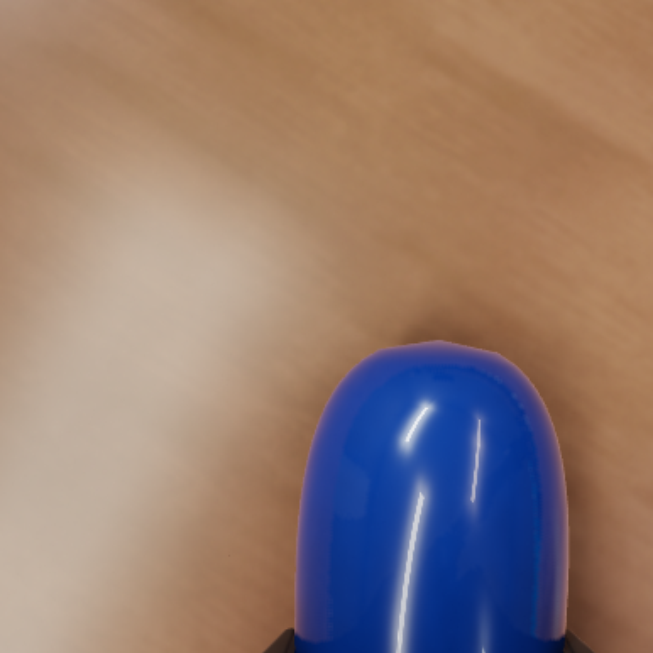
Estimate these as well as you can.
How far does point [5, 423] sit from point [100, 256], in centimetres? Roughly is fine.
~3 centimetres
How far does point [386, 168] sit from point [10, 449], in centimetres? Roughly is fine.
~8 centimetres
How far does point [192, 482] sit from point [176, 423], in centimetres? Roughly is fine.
~1 centimetre
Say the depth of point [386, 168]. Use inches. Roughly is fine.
~7 inches
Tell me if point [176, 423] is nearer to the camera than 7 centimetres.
no
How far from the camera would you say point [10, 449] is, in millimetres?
~177 millimetres
